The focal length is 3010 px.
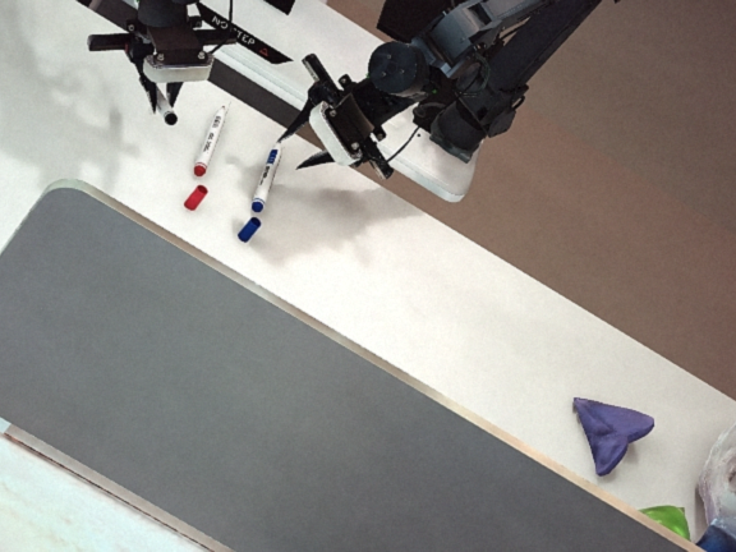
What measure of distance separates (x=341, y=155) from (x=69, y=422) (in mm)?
532

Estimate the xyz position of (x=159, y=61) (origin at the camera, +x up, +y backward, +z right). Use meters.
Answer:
(0.236, -3.320, -0.231)

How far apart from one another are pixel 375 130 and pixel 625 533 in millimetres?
685

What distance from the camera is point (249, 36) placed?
12.419 feet

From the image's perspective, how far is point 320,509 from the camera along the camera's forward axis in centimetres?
312.2

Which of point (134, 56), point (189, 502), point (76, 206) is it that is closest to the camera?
point (76, 206)

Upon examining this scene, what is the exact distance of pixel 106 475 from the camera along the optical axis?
10.327 feet

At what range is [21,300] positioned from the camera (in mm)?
3016

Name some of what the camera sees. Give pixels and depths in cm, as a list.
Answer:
- marker [274, 159]: 363.7 cm
- purple cloth [599, 427]: 364.4 cm

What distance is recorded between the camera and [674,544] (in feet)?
10.052

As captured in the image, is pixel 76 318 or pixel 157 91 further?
pixel 157 91

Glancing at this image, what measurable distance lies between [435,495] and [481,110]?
2.708 feet

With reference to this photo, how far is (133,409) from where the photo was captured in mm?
3082

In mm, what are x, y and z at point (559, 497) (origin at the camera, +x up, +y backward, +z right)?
(-225, -3052, 194)

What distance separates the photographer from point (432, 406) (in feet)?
9.862

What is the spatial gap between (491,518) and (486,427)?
12.0 cm

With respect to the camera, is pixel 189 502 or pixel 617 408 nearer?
pixel 189 502

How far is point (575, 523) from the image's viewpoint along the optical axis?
3.069m
